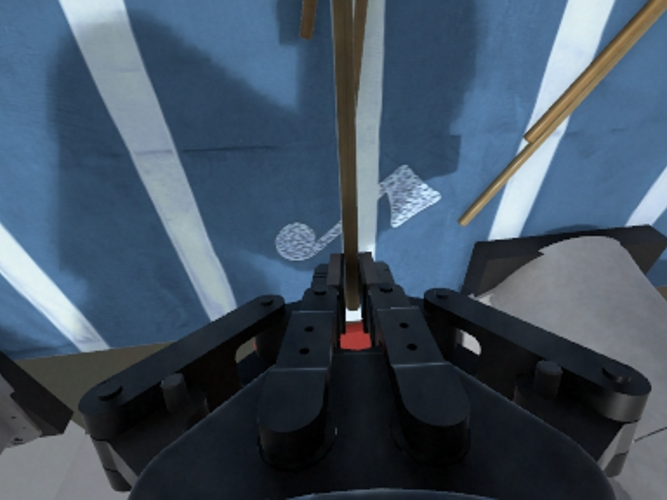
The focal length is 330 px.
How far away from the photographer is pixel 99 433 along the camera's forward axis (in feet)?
0.237

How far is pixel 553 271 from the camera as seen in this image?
0.268 meters

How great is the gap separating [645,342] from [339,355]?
0.247 m

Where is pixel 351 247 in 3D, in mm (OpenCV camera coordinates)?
(8, -1, 150)

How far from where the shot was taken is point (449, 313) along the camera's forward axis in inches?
3.95

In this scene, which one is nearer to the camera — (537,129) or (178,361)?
(178,361)

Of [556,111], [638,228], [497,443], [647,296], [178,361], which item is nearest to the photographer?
[497,443]

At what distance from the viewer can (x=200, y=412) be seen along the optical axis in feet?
0.263

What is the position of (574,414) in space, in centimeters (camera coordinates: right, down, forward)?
(5.3, 3.7, 7.1)

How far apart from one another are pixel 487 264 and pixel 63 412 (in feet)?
1.594

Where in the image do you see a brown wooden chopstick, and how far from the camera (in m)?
[348, 207], 0.139 m

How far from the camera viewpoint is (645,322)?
0.734ft

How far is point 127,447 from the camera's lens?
0.071 metres

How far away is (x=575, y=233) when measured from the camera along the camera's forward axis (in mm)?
297

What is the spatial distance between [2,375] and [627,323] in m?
0.533

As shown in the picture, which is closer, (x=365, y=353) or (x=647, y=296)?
(x=365, y=353)

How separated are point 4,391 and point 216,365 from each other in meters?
0.372

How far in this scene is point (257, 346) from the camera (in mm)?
112
